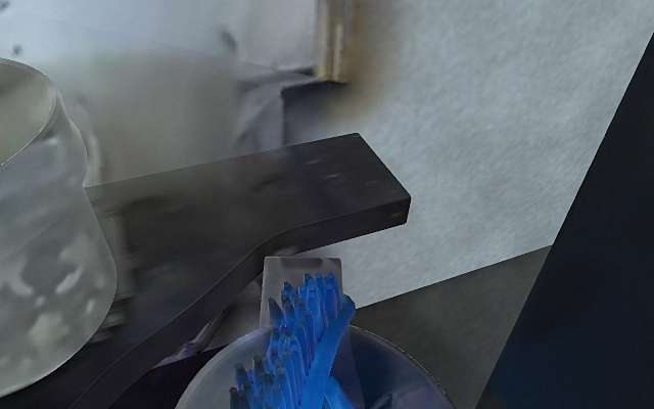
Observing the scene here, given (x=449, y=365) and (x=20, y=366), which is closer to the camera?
(x=20, y=366)

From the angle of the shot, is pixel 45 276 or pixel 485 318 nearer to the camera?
pixel 45 276

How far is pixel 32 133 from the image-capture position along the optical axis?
17.8 centimetres

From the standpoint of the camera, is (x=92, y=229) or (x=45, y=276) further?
(x=92, y=229)

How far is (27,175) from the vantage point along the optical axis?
13.0 centimetres

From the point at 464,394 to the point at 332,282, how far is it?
60.8 cm

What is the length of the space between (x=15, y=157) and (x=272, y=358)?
0.084m

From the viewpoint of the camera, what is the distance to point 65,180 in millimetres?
144

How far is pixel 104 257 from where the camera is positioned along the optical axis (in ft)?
0.591

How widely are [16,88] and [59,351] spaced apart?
8.6 cm

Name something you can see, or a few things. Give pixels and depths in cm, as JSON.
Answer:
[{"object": "blue brush", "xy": [309, 346], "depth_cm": 10.6}]

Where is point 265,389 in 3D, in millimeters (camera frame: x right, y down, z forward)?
(-10, 30, 84)

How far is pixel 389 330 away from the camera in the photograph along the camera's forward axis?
46.6 centimetres

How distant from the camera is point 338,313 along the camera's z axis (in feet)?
0.424

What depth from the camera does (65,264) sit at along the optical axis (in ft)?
0.508

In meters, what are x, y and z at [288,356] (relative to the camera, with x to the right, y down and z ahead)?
(-0.007, 0.026, 0.087)

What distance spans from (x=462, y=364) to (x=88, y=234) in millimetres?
506

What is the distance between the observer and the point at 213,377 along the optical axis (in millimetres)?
172
